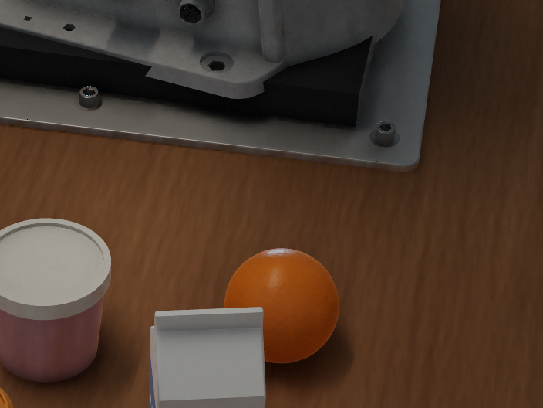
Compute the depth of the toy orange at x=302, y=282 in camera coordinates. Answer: 0.973 metres
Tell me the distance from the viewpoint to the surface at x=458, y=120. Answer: 1.138 metres
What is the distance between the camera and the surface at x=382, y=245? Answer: 1.063 metres
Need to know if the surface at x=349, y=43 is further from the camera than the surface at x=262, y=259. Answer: yes
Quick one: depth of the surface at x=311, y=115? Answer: 1.120 metres
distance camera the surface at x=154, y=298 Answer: 1.028 metres
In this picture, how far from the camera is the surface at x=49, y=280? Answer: 0.962 metres
